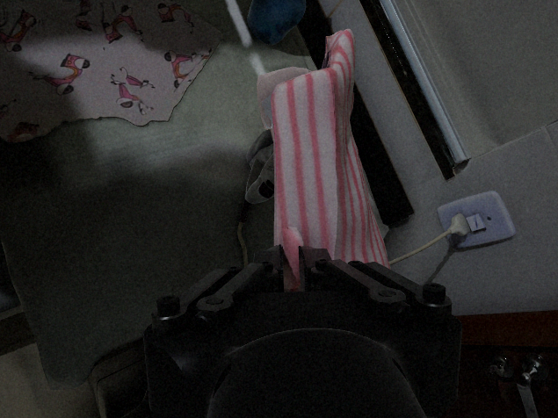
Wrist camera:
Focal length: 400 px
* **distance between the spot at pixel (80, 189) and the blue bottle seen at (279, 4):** 18.3 in
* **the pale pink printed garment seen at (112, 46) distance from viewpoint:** 26.3 in
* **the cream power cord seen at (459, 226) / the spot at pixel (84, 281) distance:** 22.5 in
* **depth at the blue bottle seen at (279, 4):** 28.4 in
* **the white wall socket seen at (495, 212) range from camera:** 24.3 in
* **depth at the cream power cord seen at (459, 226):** 25.6 in
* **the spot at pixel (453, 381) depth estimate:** 4.5 in
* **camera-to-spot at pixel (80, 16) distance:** 25.9 in
